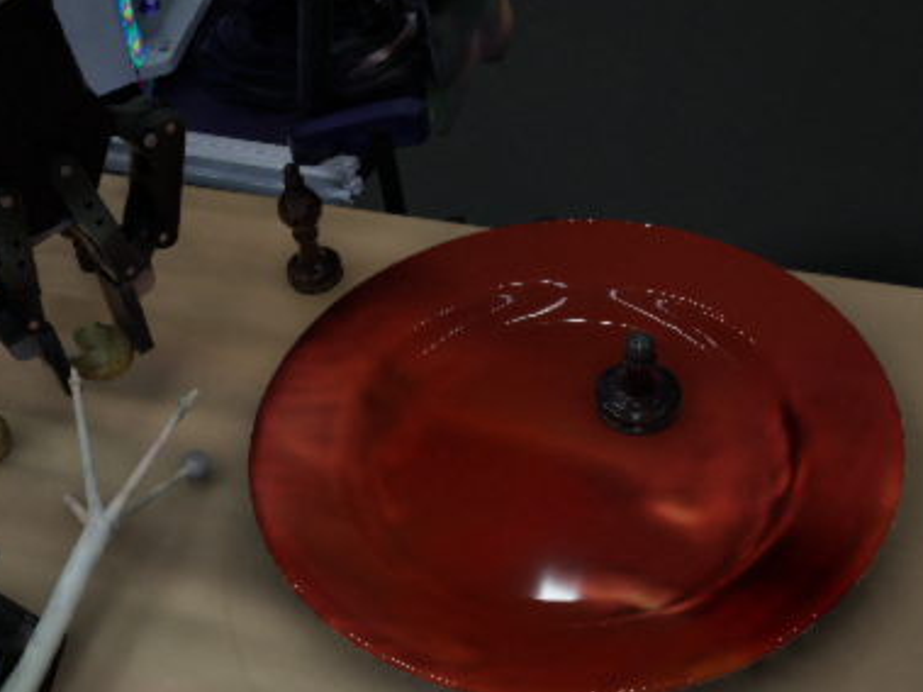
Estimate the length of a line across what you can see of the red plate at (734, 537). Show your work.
Physical size ≈ 25.4 cm
Edge pixels: (249, 461), (905, 461)
Size in the image = 905 − 249 = 656 px
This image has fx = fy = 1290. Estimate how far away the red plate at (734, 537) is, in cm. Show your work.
Depth = focal length × physical size ÷ size in the image = 1290 × 25.4 ÷ 656 = 49.9 cm
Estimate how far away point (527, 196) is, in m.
2.215
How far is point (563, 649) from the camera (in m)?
0.449
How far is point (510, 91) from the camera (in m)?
2.440
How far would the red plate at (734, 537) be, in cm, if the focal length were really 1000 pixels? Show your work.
Depth = focal length × physical size ÷ size in the image = 1000 × 25.4 ÷ 656 = 38.7 cm
